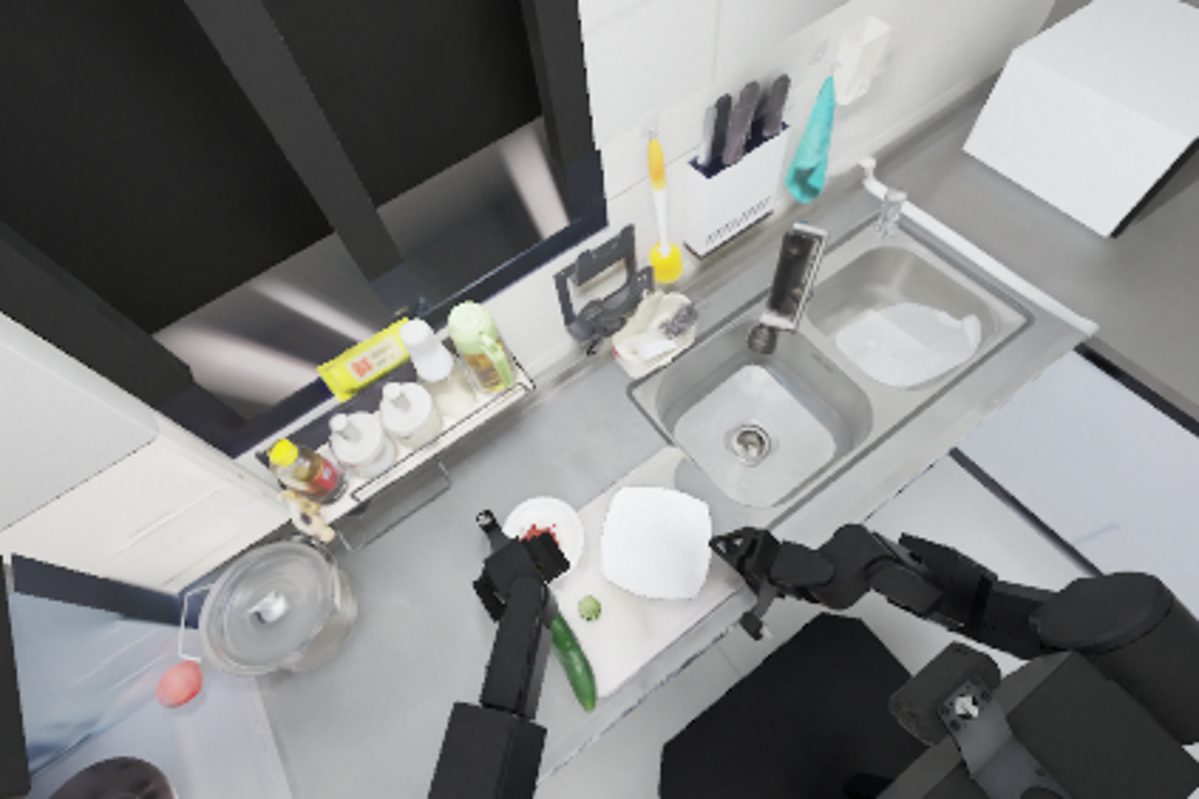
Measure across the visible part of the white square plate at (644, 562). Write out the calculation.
Real size ≈ 18.3 cm
Opposite edges: (656, 488), (656, 597)
Size in pixels = 597 − 488 = 109 px
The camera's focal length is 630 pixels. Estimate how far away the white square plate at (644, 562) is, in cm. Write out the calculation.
Depth = focal length × real size ÷ size in pixels = 630 × 18.3 ÷ 109 = 105.8 cm
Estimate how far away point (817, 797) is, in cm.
132.5
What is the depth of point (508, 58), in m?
1.086
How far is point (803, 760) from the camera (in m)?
1.361
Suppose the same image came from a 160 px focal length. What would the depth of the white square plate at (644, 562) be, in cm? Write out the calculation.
Depth = focal length × real size ÷ size in pixels = 160 × 18.3 ÷ 109 = 26.9 cm
